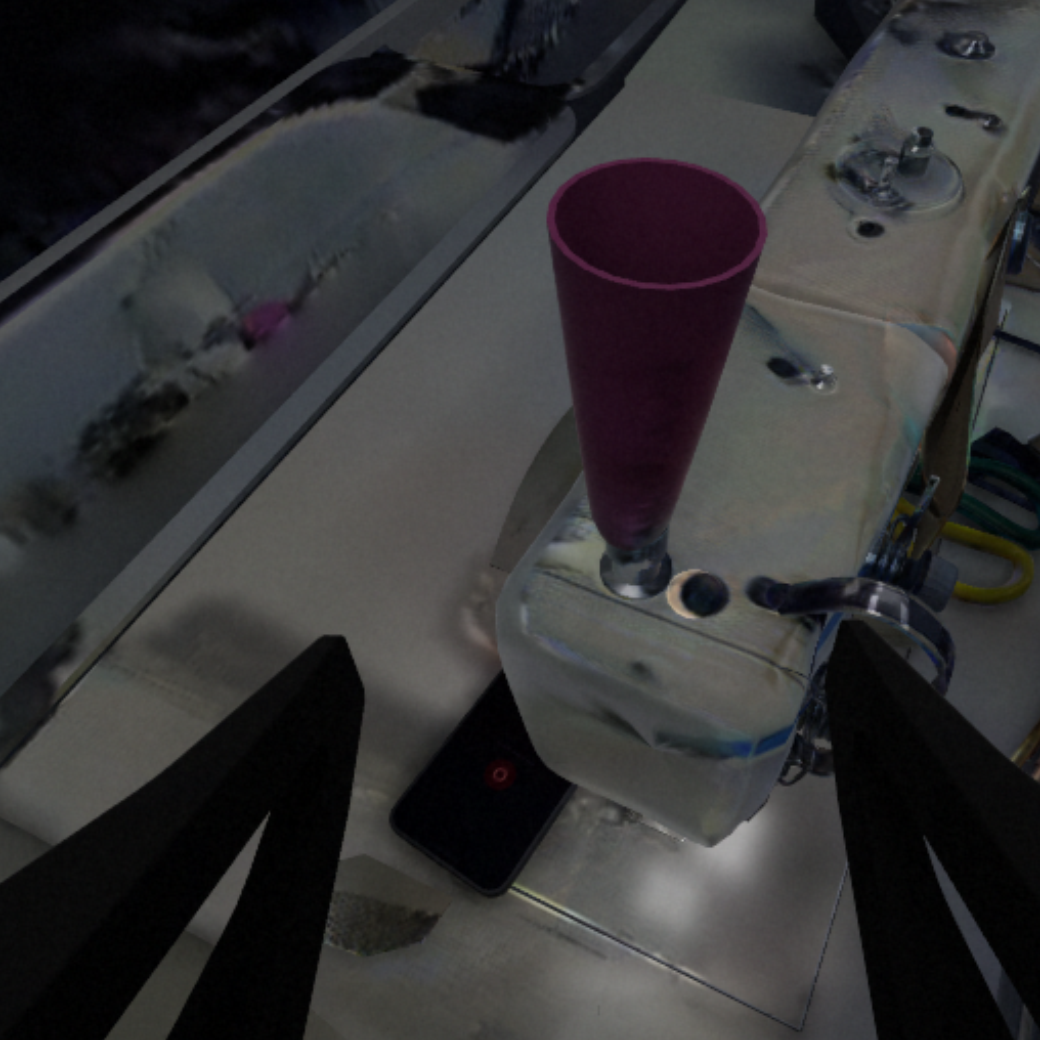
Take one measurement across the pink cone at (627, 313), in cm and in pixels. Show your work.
Actual span ≈ 5.9 cm
Endpoints: (581, 457), (677, 160)
Span in the image = √((677 − 581)² + (457 − 160)²) = 312 px
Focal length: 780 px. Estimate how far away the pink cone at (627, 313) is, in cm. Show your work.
Distance = focal length × actual span / span in the image = 780 × 5.9 / 312 = 14.8 cm
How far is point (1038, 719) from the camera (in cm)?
43.8
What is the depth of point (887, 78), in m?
0.367
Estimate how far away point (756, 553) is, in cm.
22.1
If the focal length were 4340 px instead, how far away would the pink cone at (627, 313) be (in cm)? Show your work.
Distance = focal length × actual span / span in the image = 4340 × 5.9 / 312 = 82.1 cm
